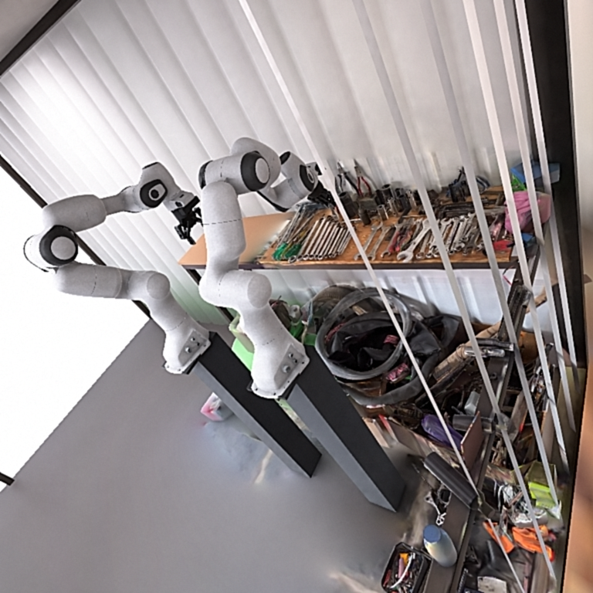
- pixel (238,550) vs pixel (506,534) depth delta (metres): 0.48
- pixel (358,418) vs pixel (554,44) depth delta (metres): 0.51
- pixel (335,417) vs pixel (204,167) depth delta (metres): 0.32
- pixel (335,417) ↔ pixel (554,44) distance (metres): 1.31
